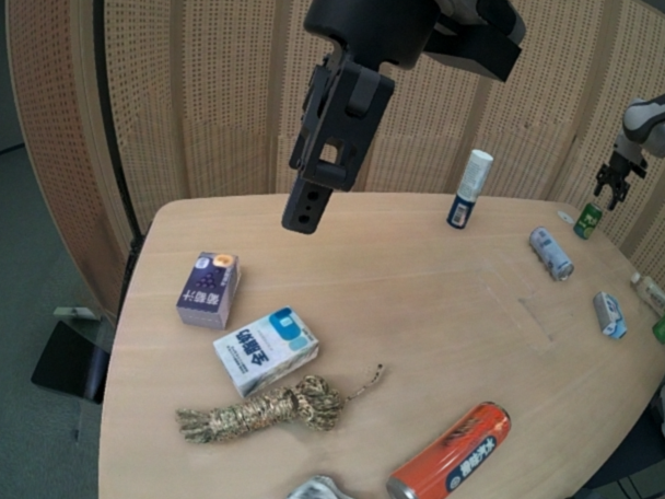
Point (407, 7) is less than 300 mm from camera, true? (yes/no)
Yes.
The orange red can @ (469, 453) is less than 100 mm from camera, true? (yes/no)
No.
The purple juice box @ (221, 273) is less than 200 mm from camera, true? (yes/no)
No.
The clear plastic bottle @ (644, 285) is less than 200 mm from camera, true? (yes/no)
No.
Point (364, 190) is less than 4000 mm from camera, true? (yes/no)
Yes.
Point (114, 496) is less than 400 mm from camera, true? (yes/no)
Yes.
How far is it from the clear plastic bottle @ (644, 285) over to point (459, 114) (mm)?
About 1105 mm.
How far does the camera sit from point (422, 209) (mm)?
About 645 mm.
